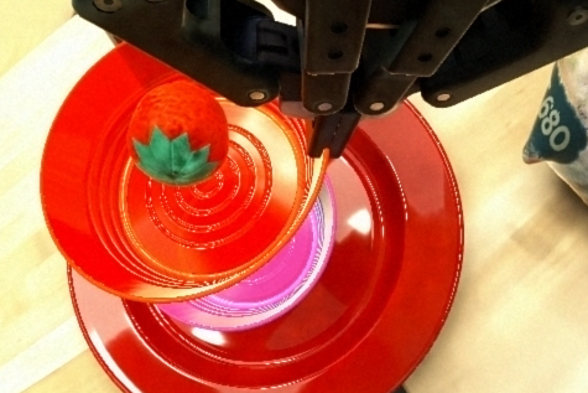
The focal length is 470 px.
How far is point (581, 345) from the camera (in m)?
0.21
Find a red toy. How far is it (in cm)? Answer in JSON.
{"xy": [175, 114], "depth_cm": 18.2}
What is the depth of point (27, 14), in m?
0.97
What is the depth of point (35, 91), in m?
0.41
